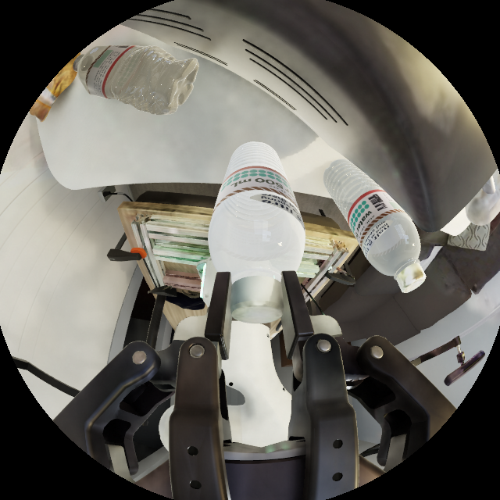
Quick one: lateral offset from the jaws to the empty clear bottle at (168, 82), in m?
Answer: left: 0.076
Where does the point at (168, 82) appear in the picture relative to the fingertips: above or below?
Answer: above
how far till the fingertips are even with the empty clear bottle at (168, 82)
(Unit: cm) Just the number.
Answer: 9.4
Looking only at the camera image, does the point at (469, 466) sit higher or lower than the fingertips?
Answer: lower
